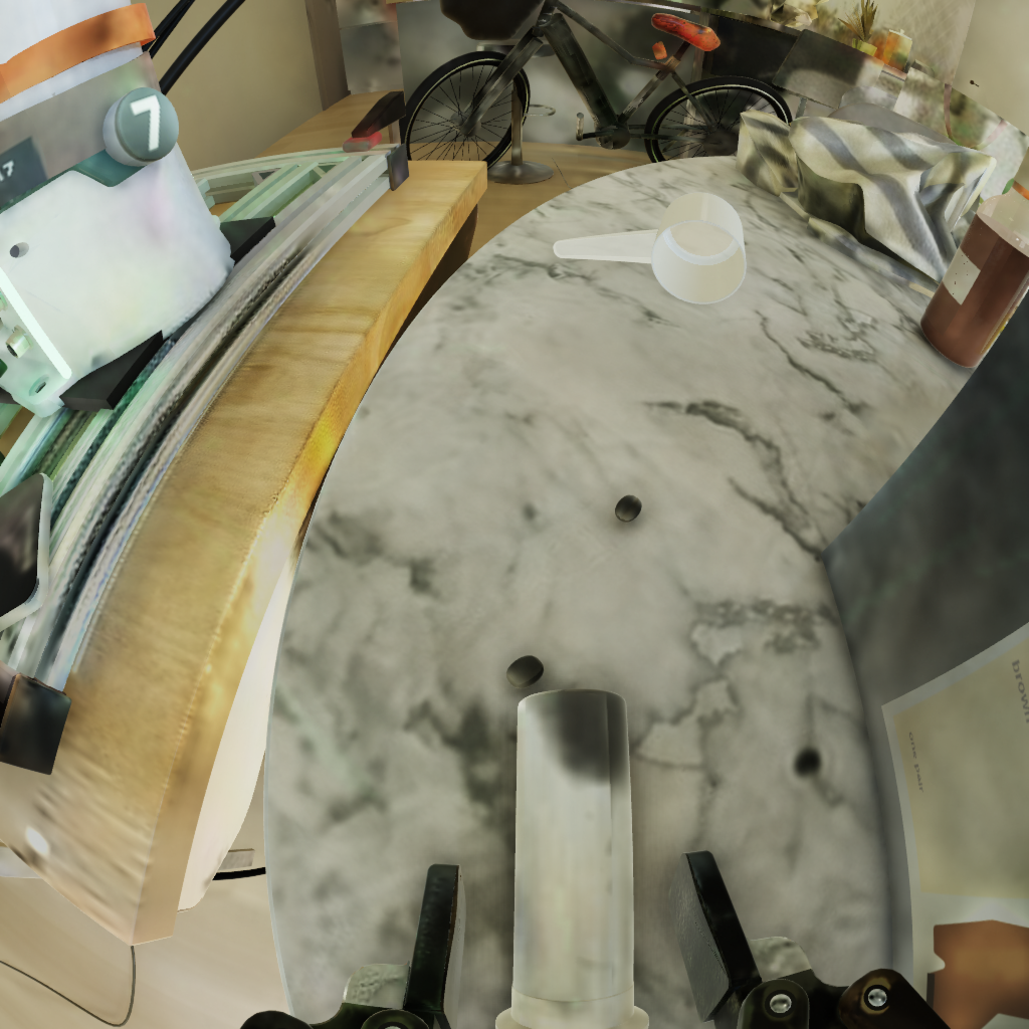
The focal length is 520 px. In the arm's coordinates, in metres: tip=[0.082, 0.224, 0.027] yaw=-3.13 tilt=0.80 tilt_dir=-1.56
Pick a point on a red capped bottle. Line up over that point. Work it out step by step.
Red capped bottle: at (987, 269)
Where the gripper would land: (566, 868)
Error right in the image: about 0.245 m
Error up in the image: about 0.221 m
Image right, in the arm's axes = (cos(yaw), sin(yaw)) = (cos(-3.13), sin(-3.13)) = (-1.000, -0.012)
Image up, in the arm's axes = (-sin(yaw), cos(yaw)) = (0.012, -1.000)
Move = error right * image right + error up * image up = 0.245 * (-1.000, -0.012) + 0.221 * (0.012, -1.000) = (-0.242, -0.224) m
Goal = tip + move = (0.082, 0.224) + (-0.242, -0.224) = (-0.160, 0.000) m
Distance to move = sqrt((-0.242)^2 + (-0.224)^2) = 0.330 m
Lined up already (within 0.02 m)? 0.330 >= 0.02, so no
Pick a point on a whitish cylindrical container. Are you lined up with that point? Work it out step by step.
Whitish cylindrical container: at (566, 726)
Where the gripper would land: (566, 868)
Error right in the image: about -0.002 m
Error up in the image: about 0.035 m
Image right, in the arm's axes = (cos(yaw), sin(yaw)) = (cos(-3.13), sin(-3.13)) = (-1.000, -0.012)
Image up, in the arm's axes = (-sin(yaw), cos(yaw)) = (0.012, -1.000)
Move = error right * image right + error up * image up = -0.002 * (-1.000, -0.012) + 0.035 * (0.012, -1.000) = (0.002, -0.035) m
Goal = tip + move = (0.082, 0.224) + (0.002, -0.035) = (0.084, 0.189) m
Distance to move = sqrt(0.002^2 + (-0.035)^2) = 0.035 m
Lined up (within 0.02 m)? 0.035 >= 0.02, so no
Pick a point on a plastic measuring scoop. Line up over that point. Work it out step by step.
Plastic measuring scoop: at (687, 250)
Where the gripper would land: (566, 868)
Error right in the image: about 0.086 m
Error up in the image: about 0.280 m
Image right, in the arm's axes = (cos(yaw), sin(yaw)) = (cos(-3.13), sin(-3.13)) = (-1.000, -0.012)
Image up, in the arm's axes = (-sin(yaw), cos(yaw)) = (0.012, -1.000)
Move = error right * image right + error up * image up = 0.086 * (-1.000, -0.012) + 0.280 * (0.012, -1.000) = (-0.083, -0.281) m
Goal = tip + move = (0.082, 0.224) + (-0.083, -0.281) = (-0.001, -0.057) m
Distance to move = sqrt((-0.083)^2 + (-0.281)^2) = 0.293 m
Lined up already (within 0.02 m)? 0.293 >= 0.02, so no
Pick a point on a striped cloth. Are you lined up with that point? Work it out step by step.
Striped cloth: at (859, 190)
Where the gripper would land: (566, 868)
Error right in the image: about 0.226 m
Error up in the image: about 0.338 m
Image right, in the arm's axes = (cos(yaw), sin(yaw)) = (cos(-3.13), sin(-3.13)) = (-1.000, -0.012)
Image up, in the arm's axes = (-sin(yaw), cos(yaw)) = (0.012, -1.000)
Move = error right * image right + error up * image up = 0.226 * (-1.000, -0.012) + 0.338 * (0.012, -1.000) = (-0.222, -0.341) m
Goal = tip + move = (0.082, 0.224) + (-0.222, -0.341) = (-0.140, -0.117) m
Distance to move = sqrt((-0.222)^2 + (-0.341)^2) = 0.407 m
Lined up (within 0.02 m)? 0.407 >= 0.02, so no
